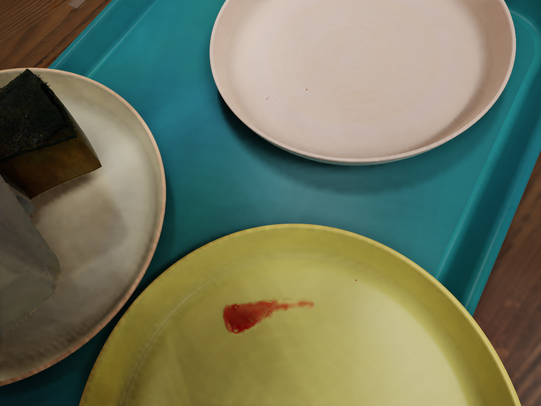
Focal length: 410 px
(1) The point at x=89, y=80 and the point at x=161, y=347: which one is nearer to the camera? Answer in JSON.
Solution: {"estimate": "point at x=161, y=347"}
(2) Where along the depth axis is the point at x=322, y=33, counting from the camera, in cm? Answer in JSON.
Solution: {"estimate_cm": 28.3}
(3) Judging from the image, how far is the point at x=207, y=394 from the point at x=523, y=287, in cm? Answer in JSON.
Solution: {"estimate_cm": 16.5}
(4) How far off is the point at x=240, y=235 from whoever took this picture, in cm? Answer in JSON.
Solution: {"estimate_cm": 20.9}
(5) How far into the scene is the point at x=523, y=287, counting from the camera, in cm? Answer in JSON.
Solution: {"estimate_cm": 20.8}
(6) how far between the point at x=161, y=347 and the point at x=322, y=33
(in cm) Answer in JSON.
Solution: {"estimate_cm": 22.4}
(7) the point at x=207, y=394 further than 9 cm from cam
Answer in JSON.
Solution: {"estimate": true}
